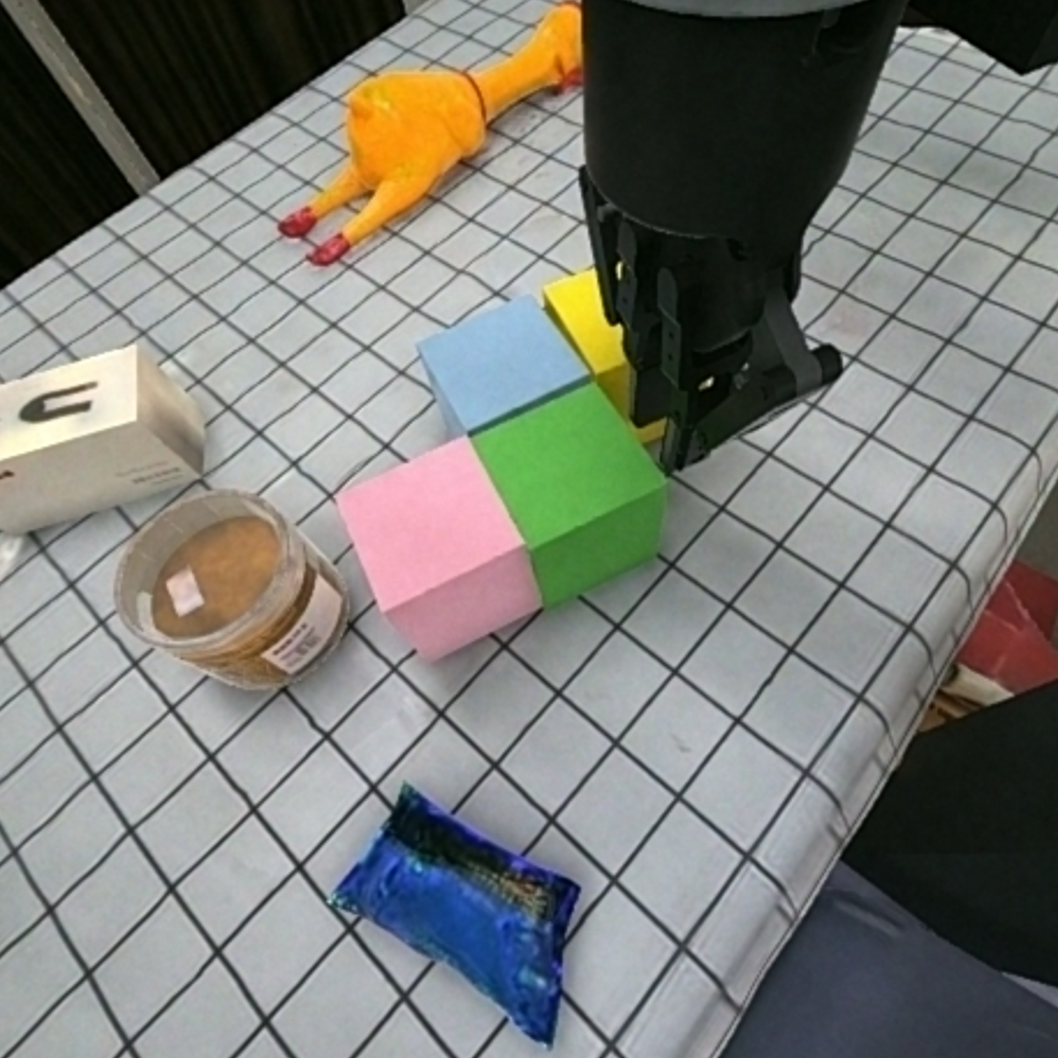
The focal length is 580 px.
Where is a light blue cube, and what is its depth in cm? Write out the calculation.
Pixel: (526, 357)
Edge pixels: (435, 393), (562, 336)
Size in the image = √((562 − 435)² + (393 − 336)²) = 139 px
Physical size ≈ 7.4 cm
Depth = focal length × physical size ÷ size in the image = 580 × 7.4 ÷ 139 = 30.9 cm
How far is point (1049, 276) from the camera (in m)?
0.379
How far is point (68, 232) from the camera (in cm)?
74.5
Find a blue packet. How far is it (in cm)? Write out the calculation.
Pixel: (466, 924)
Edge pixels: (370, 844), (562, 966)
Size in the image = √((562 − 370)² + (966 − 844)²) = 227 px
Physical size ≈ 9.6 cm
Depth = focal length × physical size ÷ size in the image = 580 × 9.6 ÷ 227 = 24.5 cm
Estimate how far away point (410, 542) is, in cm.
25.7
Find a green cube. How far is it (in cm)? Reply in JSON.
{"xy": [589, 540], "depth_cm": 26.8}
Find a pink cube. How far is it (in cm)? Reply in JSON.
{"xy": [443, 547], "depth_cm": 25.5}
